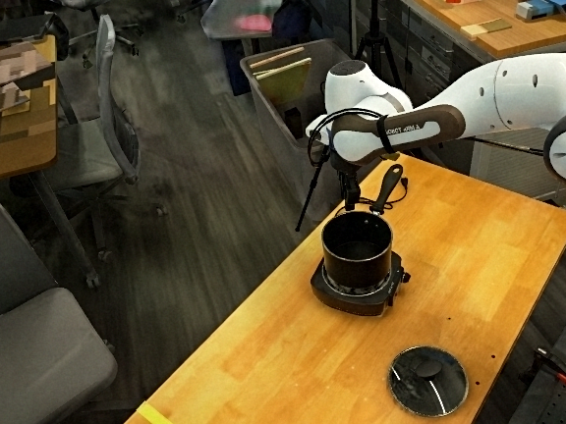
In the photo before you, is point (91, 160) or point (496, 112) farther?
point (91, 160)

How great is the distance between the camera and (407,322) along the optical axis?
124.9 cm

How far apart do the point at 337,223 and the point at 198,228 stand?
4.868 feet

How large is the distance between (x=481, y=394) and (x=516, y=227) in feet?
1.747

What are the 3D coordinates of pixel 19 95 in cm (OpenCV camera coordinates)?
(-106.5, -47.2, 224.4)

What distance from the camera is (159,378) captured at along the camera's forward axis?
2065mm

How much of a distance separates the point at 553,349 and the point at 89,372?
1261 millimetres

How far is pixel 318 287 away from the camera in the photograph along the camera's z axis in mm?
1278

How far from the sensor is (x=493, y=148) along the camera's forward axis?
2050 millimetres

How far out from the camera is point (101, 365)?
1.620m

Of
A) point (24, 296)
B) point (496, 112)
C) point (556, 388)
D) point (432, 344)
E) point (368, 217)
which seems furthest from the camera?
point (24, 296)

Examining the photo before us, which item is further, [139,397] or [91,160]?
[91,160]

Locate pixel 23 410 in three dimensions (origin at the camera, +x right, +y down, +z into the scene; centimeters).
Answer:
(-72.1, 55.4, 154.2)

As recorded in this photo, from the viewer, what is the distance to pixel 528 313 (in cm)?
122.7

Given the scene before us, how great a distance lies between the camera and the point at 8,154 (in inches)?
79.02

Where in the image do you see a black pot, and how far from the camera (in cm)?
(351, 245), 133.5 cm

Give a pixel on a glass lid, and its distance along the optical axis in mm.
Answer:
(425,374), 1079 mm

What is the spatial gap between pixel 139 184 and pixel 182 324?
1036mm

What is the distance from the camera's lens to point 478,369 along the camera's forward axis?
3.732 feet
